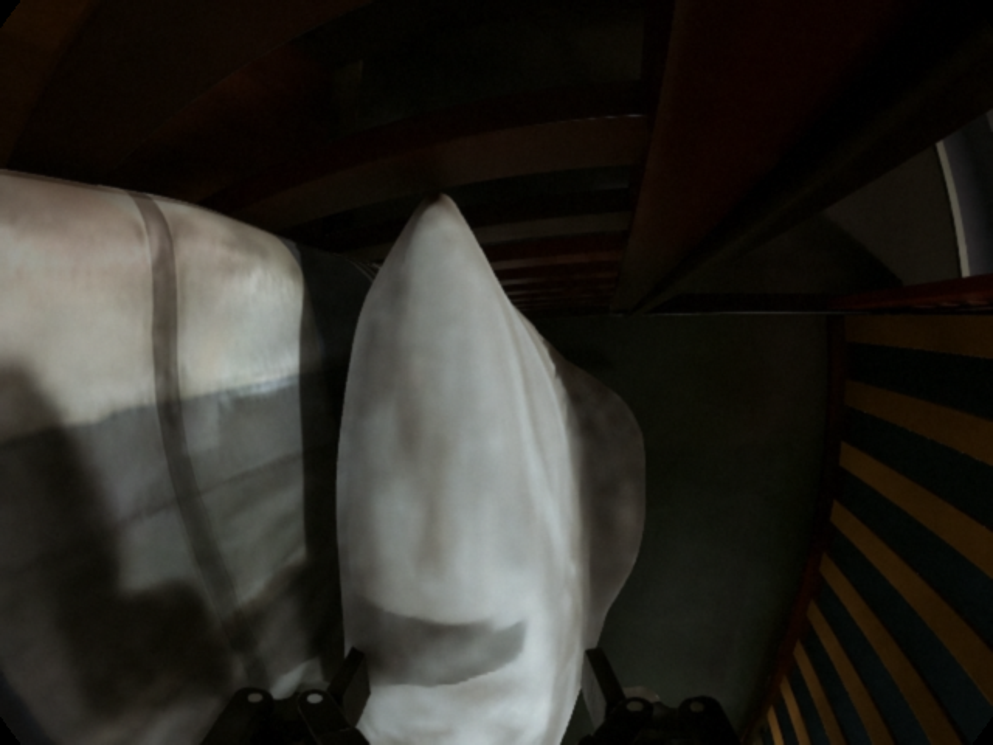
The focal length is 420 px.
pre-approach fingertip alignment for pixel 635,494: right by 0.140 meters, up by 0.021 meters
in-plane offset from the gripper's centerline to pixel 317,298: left by 0.073 meters, up by 0.154 meters
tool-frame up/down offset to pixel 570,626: down by 0.035 meters
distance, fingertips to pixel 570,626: 0.104 meters
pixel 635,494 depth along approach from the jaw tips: 0.220 meters
